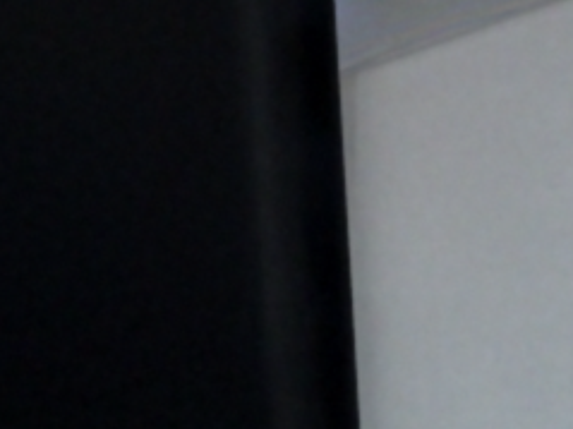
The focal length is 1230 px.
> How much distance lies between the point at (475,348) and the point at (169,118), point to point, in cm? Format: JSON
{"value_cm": 5}
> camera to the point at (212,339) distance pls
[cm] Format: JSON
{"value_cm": 14}
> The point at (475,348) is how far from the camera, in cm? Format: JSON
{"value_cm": 15}
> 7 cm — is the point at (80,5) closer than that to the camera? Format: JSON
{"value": false}
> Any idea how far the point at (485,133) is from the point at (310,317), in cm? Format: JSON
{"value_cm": 3}
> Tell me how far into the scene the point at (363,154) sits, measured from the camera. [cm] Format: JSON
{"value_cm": 14}
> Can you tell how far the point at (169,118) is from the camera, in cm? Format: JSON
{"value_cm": 13}
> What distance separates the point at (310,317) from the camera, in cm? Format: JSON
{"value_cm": 14}
